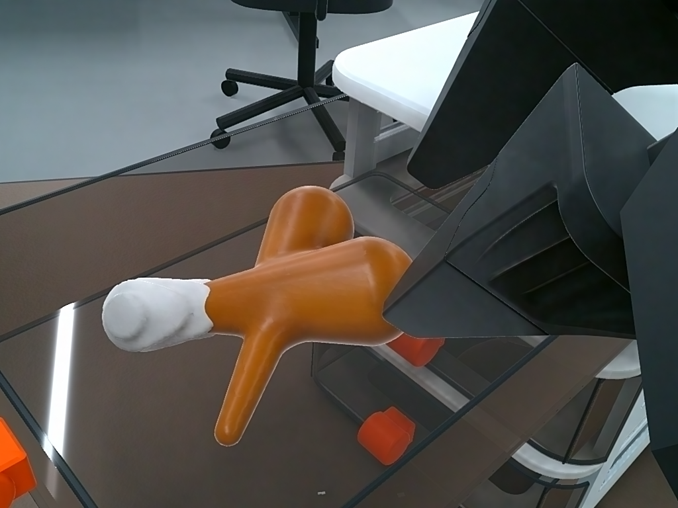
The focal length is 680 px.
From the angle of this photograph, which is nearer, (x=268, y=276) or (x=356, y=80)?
(x=268, y=276)

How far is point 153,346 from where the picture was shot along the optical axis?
0.586 feet

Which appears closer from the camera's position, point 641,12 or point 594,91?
point 594,91

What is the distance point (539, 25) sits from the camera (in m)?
0.15

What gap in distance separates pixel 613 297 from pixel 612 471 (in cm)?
18.2

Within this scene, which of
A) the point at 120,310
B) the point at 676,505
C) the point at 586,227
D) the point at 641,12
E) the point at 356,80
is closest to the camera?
the point at 586,227

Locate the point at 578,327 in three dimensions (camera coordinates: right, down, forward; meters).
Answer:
(0.042, 0.013, 0.119)

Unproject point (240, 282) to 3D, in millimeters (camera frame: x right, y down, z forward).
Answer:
(-26, 8, 176)

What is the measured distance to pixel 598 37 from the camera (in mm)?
149

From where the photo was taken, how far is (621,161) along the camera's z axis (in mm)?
85

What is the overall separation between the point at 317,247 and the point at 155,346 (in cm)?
5.1

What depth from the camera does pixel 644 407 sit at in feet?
0.77

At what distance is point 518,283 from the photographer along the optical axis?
117 mm

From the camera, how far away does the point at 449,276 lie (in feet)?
0.40

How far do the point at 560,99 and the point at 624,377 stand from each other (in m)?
0.13

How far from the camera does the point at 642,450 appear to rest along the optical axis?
0.29 m

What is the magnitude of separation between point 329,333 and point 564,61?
0.284 ft
